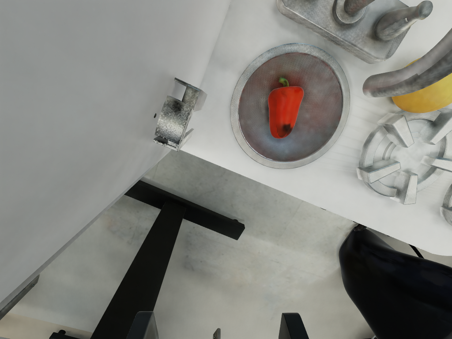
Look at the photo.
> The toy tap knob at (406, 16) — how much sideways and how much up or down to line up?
right by 17.7 cm and up by 17.3 cm
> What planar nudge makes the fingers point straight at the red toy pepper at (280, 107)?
right by 8.2 cm and up by 8.9 cm
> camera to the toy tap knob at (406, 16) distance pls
about 18.5 cm
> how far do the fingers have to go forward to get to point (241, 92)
about 20.7 cm
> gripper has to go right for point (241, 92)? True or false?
true
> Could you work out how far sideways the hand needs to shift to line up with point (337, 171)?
right by 17.2 cm
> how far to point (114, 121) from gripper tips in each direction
left by 3.7 cm, up by 8.9 cm and forward by 0.9 cm
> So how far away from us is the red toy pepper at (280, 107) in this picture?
about 27.8 cm
